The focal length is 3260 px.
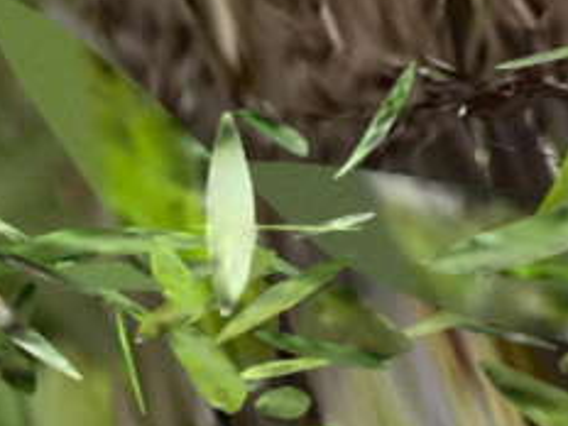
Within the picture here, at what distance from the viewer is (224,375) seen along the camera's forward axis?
15.52 inches

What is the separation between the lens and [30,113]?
53.6cm

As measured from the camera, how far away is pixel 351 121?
0.52m

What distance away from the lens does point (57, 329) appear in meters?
0.53

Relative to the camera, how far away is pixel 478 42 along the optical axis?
0.53 metres

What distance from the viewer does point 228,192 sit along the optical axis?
37.7 cm
